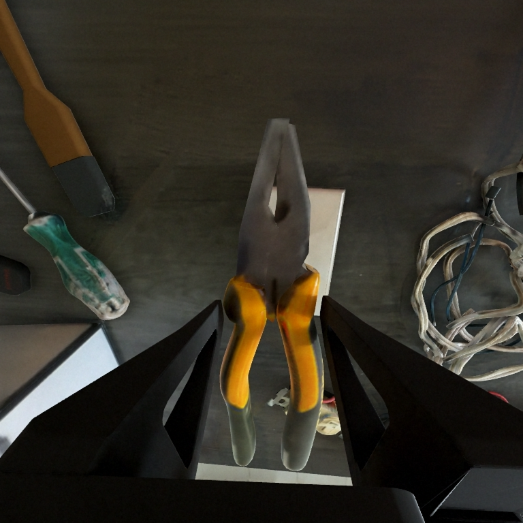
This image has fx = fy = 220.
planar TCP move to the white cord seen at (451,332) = 17.5 centimetres right / 8.6 centimetres down.
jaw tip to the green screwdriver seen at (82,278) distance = 18.6 centimetres.
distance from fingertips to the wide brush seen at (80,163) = 19.6 centimetres.
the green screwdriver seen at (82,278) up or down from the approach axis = Down.
